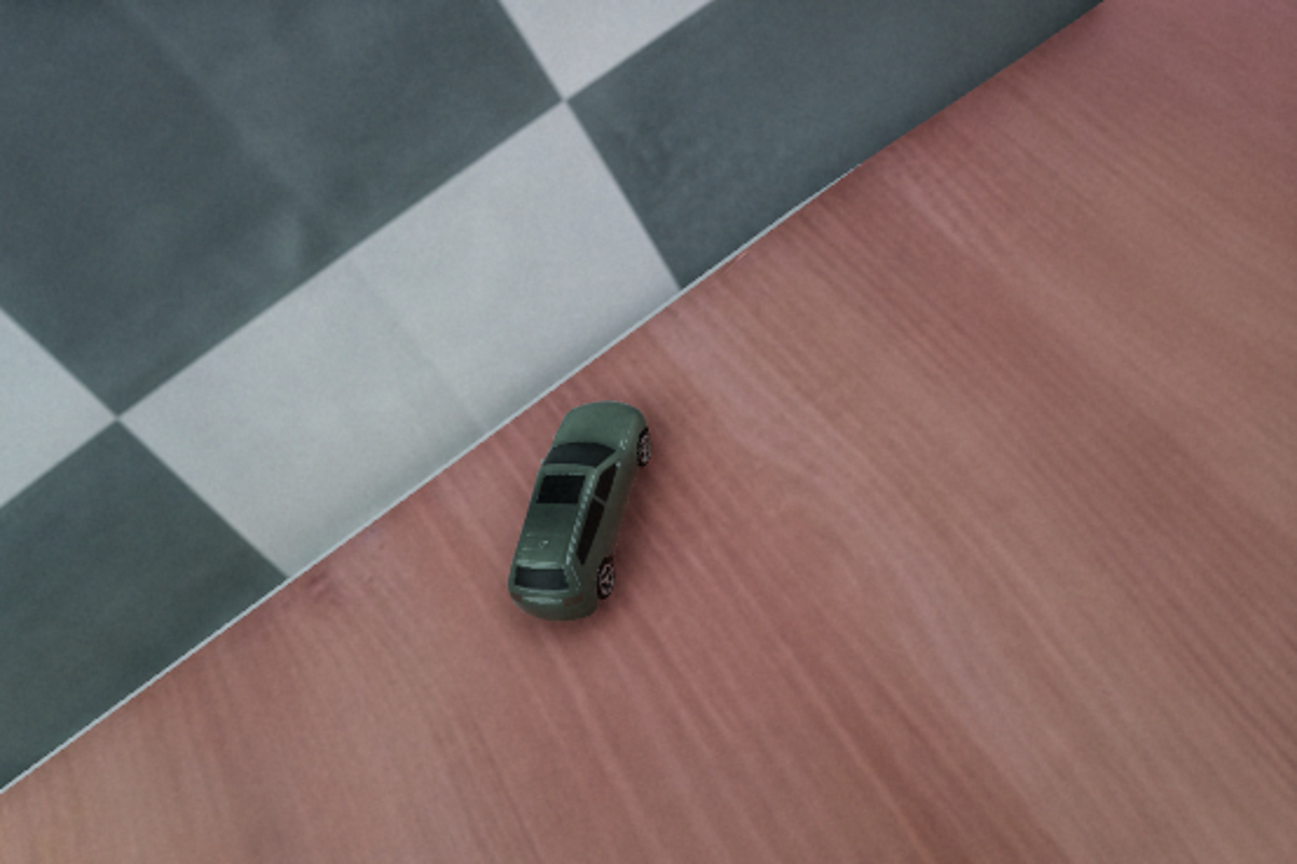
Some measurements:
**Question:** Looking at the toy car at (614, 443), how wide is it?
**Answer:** ~1.0 inches

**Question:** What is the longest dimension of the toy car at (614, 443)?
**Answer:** ~2.7 inches

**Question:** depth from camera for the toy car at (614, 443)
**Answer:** ~15.5 inches

